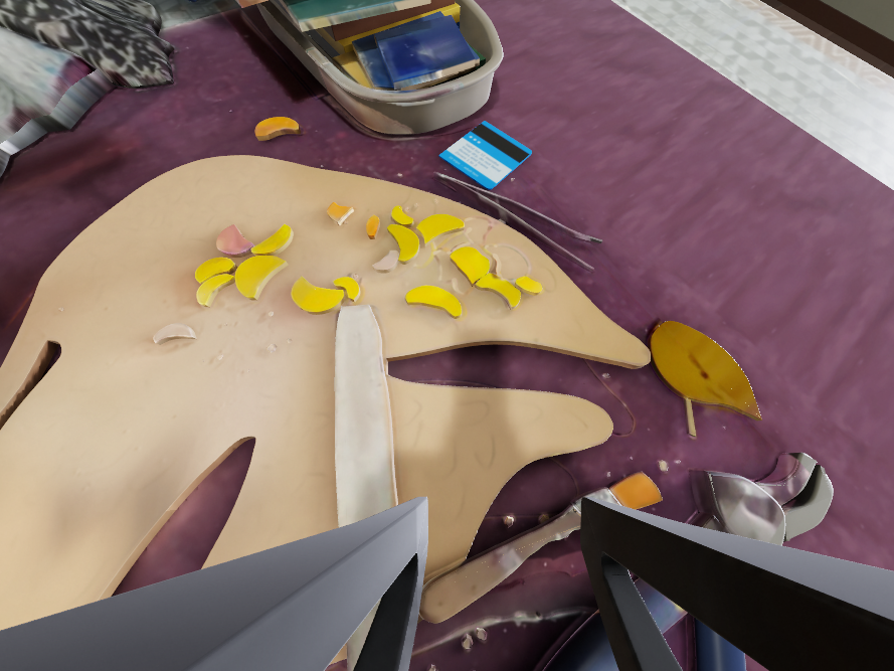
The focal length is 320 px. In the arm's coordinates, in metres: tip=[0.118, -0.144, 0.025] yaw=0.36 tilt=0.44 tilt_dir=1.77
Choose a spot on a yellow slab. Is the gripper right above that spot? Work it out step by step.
Yellow slab: pixel (346, 42)
Spot straight below the gripper: (481, 499)
Gap right in the image ≈ -0.097 m
Gap up in the image ≈ 0.294 m
Image right, in the arm's axes = (cos(yaw), sin(yaw)) = (cos(0.36), sin(0.36)) = (0.936, 0.352)
Image up, in the arm's axes = (-sin(yaw), cos(yaw)) = (-0.352, 0.936)
Move = gap right × image right + gap up × image up = -0.097 × (0.936, 0.352) + 0.294 × (-0.352, 0.936) = (-0.194, 0.241) m
New position = tip + move = (0.118, -0.144) + (-0.194, 0.241) = (-0.076, 0.097) m
Length of the move = √((-0.194)² + 0.241²) = 0.309 m
Lined up (within 0.02 m)? 0.309 ≥ 0.02, so no
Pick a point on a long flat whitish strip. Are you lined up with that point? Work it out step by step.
Long flat whitish strip: pixel (366, 395)
Spot straight below the gripper: (481, 499)
Gap right in the image ≈ -0.058 m
Gap up in the image ≈ 0.047 m
Image right, in the arm's axes = (cos(yaw), sin(yaw)) = (cos(0.36), sin(0.36)) = (0.936, 0.352)
Image up, in the arm's axes = (-sin(yaw), cos(yaw)) = (-0.352, 0.936)
Move = gap right × image right + gap up × image up = -0.058 × (0.936, 0.352) + 0.047 × (-0.352, 0.936) = (-0.071, 0.024) m
New position = tip + move = (0.118, -0.144) + (-0.071, 0.024) = (0.047, -0.120) m
Length of the move = √((-0.071)² + 0.024²) = 0.075 m
Lined up (within 0.02 m)? 0.075 ≥ 0.02, so no
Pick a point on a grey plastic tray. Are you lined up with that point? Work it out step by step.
Grey plastic tray: pixel (450, 108)
Spot straight below the gripper: (481, 499)
Gap right in the image ≈ -0.023 m
Gap up in the image ≈ 0.260 m
Image right, in the arm's axes = (cos(yaw), sin(yaw)) = (cos(0.36), sin(0.36)) = (0.936, 0.352)
Image up, in the arm's axes = (-sin(yaw), cos(yaw)) = (-0.352, 0.936)
Move = gap right × image right + gap up × image up = -0.023 × (0.936, 0.352) + 0.260 × (-0.352, 0.936) = (-0.113, 0.235) m
New position = tip + move = (0.118, -0.144) + (-0.113, 0.235) = (0.005, 0.091) m
Length of the move = √((-0.113)² + 0.235²) = 0.261 m
Lined up (within 0.02 m)? 0.261 ≥ 0.02, so no
